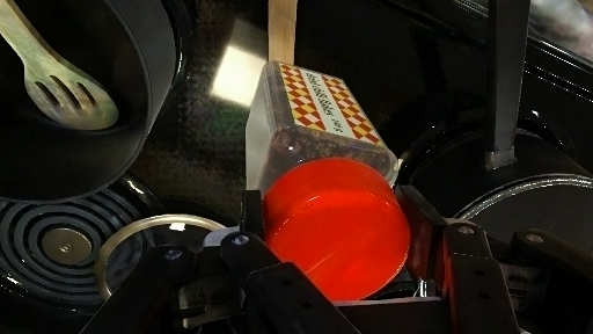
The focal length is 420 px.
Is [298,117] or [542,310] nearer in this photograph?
[542,310]

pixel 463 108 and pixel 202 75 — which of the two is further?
pixel 463 108

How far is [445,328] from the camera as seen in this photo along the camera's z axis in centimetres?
9.2

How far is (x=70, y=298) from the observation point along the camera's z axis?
1.656 ft

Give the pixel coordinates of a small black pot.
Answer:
[468,165]

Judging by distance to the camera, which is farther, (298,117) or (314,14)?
(314,14)

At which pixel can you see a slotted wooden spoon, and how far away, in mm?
[48, 67], 311 mm

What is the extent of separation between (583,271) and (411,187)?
6.8cm

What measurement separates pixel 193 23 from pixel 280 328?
0.34 m

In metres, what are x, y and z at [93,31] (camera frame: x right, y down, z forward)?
(-0.170, -0.113, 0.352)

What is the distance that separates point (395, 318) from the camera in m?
0.10

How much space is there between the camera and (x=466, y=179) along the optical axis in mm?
389

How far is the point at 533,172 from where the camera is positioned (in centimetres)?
36.4

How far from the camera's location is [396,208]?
0.15 meters

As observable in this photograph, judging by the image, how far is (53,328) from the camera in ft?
1.78

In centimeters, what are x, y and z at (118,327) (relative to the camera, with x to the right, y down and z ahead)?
(-3.7, 3.3, 8.7)

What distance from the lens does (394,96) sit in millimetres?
426

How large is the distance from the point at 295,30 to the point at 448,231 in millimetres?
299
